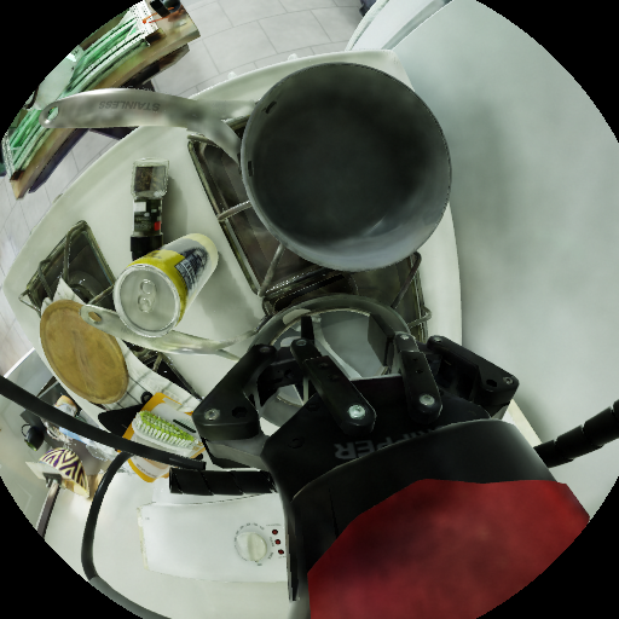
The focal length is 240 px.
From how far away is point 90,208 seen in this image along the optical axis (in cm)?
20.4

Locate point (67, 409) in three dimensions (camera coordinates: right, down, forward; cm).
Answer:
(-78.5, 32.3, 45.2)

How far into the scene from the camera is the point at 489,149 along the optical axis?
0.186 meters

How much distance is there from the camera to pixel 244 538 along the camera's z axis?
233 mm

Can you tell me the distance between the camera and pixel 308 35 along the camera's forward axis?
0.671m

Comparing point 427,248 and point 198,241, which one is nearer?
point 198,241

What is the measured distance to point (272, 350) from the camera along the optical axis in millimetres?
115

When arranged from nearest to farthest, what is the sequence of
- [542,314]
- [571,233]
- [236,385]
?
1. [236,385]
2. [571,233]
3. [542,314]

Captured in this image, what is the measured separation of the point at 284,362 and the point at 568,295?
1.004 feet

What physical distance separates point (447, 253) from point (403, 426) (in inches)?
12.49

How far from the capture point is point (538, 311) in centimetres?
21.4

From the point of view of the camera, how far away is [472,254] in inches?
12.52

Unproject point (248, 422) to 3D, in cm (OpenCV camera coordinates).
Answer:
(-2.0, 3.6, 7.1)

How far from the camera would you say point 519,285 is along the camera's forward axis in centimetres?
23.9

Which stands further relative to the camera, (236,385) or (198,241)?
(198,241)

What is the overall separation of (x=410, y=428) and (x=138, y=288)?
0.168 meters

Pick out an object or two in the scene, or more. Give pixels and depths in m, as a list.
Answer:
- grey saucepan (362, 166): 0.216 m
- brown round board (91, 377): 0.249 m
- tall yellow can (151, 293): 0.134 m
- checked cloth (133, 394): 0.284 m
- grate (262, 289): 0.259 m
- jar (152, 192): 0.193 m

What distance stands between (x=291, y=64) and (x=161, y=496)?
2.609 feet
